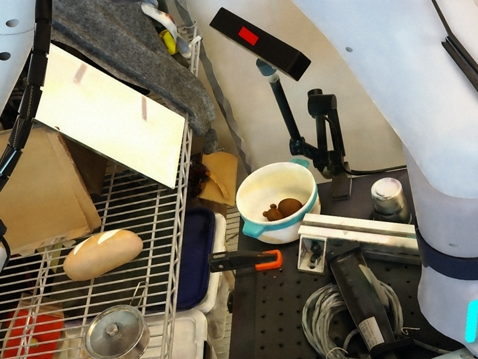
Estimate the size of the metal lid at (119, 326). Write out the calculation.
Actual span ≈ 9.9 cm
Endpoints: (90, 356), (137, 309)
Apparent span = √((137 − 90)² + (356 − 309)²) = 66 px
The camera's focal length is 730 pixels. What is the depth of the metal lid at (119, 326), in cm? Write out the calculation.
Depth = focal length × actual span ÷ apparent span = 730 × 9.9 ÷ 66 = 109.5 cm
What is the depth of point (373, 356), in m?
0.891
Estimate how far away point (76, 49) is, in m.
1.357
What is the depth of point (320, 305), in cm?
99.8
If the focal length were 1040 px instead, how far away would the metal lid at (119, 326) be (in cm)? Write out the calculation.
Depth = focal length × actual span ÷ apparent span = 1040 × 9.9 ÷ 66 = 156.0 cm
